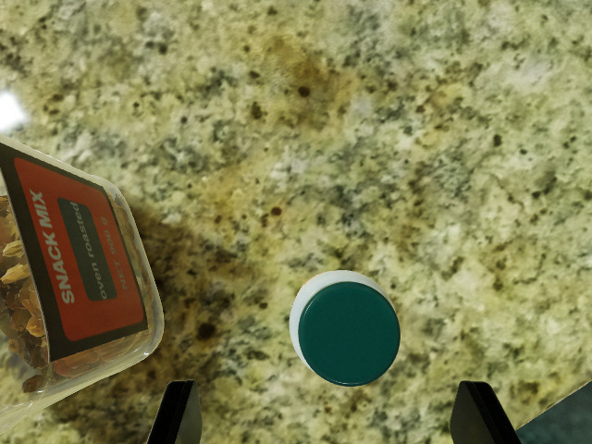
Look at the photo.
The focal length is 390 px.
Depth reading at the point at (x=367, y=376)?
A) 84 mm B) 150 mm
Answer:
B) 150 mm
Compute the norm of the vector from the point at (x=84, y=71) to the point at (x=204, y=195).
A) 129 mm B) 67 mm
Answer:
A) 129 mm
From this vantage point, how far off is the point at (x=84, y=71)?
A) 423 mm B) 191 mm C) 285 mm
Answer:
C) 285 mm
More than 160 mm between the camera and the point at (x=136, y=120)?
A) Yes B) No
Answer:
A) Yes
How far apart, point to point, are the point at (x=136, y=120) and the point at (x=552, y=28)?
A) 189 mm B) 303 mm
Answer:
B) 303 mm
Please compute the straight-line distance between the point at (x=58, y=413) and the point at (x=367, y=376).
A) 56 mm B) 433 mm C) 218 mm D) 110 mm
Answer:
C) 218 mm
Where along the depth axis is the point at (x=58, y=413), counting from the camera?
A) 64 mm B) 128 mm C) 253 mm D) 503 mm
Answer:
C) 253 mm
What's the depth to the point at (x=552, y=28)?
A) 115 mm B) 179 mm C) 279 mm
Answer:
C) 279 mm
